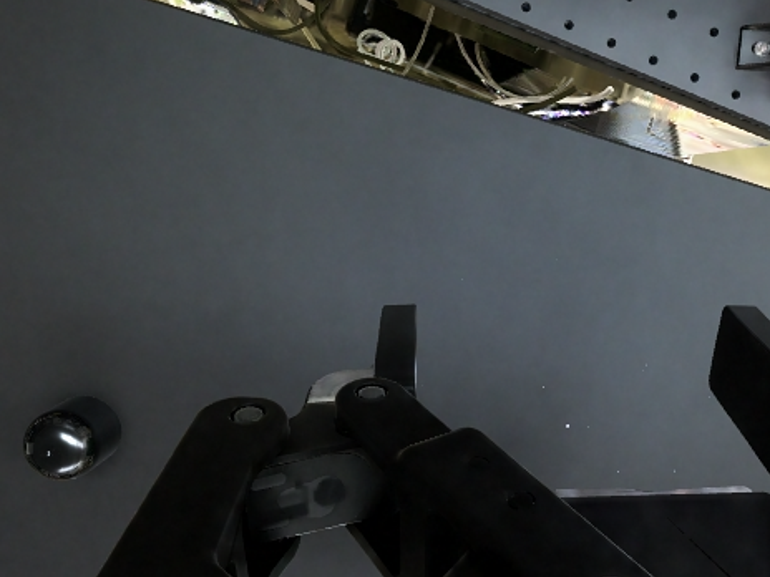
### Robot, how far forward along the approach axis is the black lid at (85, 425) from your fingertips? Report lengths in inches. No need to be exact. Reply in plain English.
Counting only the direction the gripper points, the black lid at (85, 425) is ahead of the jaw tips by 12 in.

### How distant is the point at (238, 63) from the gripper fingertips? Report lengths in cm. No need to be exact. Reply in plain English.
The distance separating the point at (238, 63) from the fingertips is 42 cm.

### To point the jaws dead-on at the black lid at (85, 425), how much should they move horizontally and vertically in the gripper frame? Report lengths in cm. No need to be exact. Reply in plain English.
To line the gripper up with the black lid at (85, 425) in its own frame, it should move 27 cm to the left and 20 cm down.

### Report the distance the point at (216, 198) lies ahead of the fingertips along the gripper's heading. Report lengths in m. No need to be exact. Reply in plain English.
Measured along the approach axis, the fingertips are short of the point at (216, 198) by 0.36 m.

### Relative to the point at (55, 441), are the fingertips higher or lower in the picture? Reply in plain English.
In the picture, the fingertips appear higher than the point at (55, 441).

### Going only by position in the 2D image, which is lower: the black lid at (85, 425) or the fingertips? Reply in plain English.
The black lid at (85, 425) is lower in the 2D image.

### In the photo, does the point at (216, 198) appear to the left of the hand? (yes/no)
Yes

